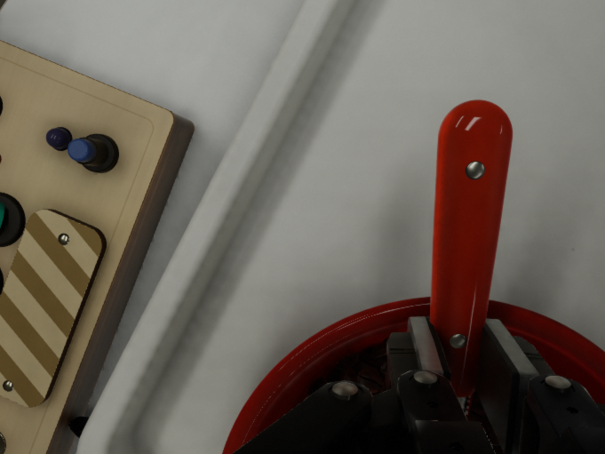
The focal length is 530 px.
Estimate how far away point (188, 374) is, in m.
0.25
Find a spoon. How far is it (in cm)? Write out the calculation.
Position in the image: (474, 191)
Endpoints: (431, 254), (494, 262)
Size in the image = sqrt((494 - 431)**2 + (262 - 254)**2) = 64 px
Physical size ~ 1.7 cm
Depth = focal length * physical size / size in the image = 530 * 1.7 / 64 = 14.1 cm
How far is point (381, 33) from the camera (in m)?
0.23
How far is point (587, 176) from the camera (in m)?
0.23
